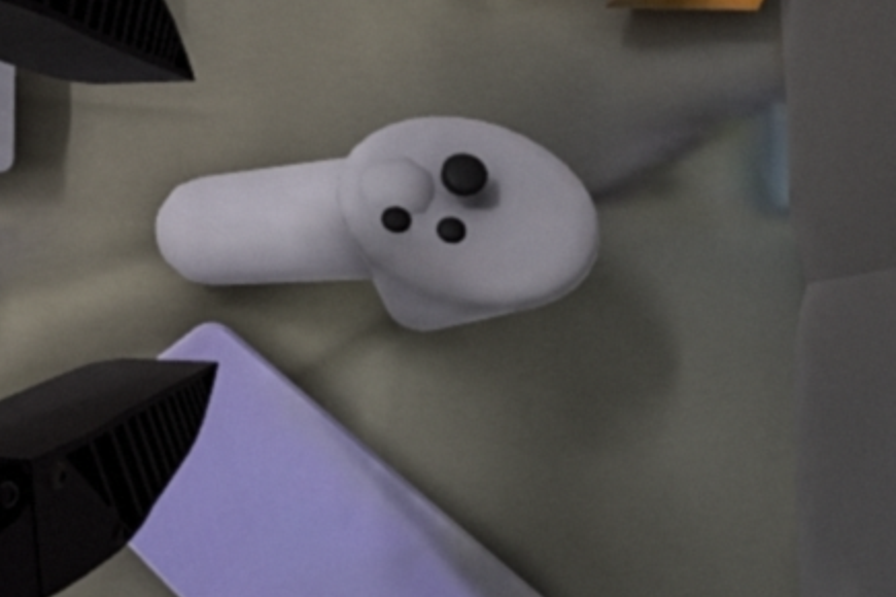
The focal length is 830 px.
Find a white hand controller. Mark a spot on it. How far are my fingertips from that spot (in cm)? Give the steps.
Where the fingertips would meet: pixel (163, 223), depth ≈ 18.2 cm
White hand controller: pixel (454, 217), depth ≈ 22.9 cm
Forward = object depth - fingertip depth = 22.9 - 18.2 = 4.7 cm
Right of the fingertips ≈ 6.4 cm
Down from the fingertips ≈ -0.8 cm
Straight-line distance = sqrt(forward^2 + right^2 + down^2) = sqrt(4.7^2 + 6.4^2 + (-0.8)^2) = 8.0 cm
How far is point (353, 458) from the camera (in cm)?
27.0
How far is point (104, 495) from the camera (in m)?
0.14
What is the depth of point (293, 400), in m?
0.27
